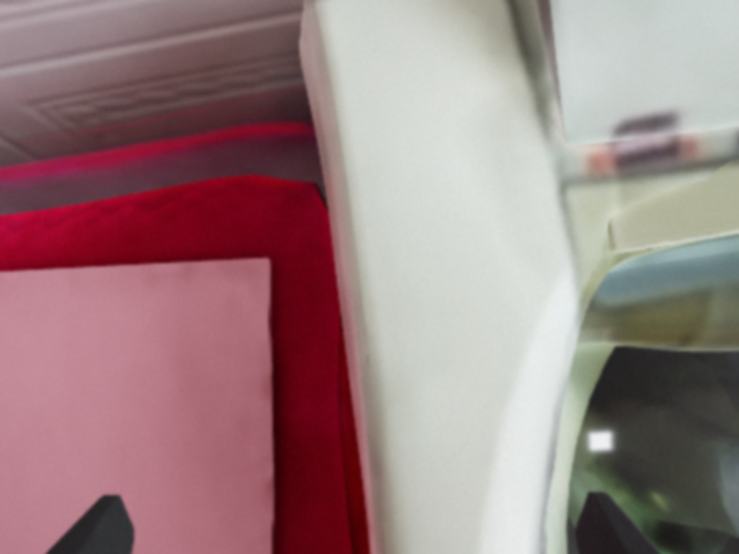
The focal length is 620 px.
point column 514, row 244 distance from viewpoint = 22 centimeters.
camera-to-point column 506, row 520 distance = 21 centimeters.
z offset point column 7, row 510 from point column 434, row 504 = 12 centimeters.
